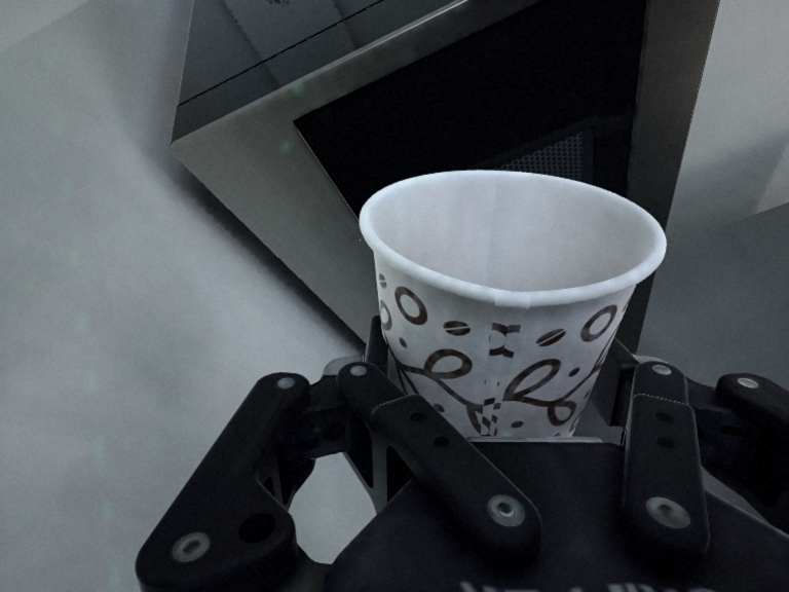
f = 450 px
To line the gripper up with pixel (x=64, y=20), it should move 19.5 cm left and 12.3 cm up.
I can touch pixel (x=252, y=142) with my fingertips by moving 10.6 cm left, 6.6 cm up and 8.8 cm forward.
Seen from the gripper's frame, the fingertips reach pixel (x=422, y=47) by moving 1.9 cm left, 10.8 cm up and 8.0 cm forward.
Only counting the approach direction, pixel (x=64, y=20) is forward of the fingertip plane by 9.8 cm.
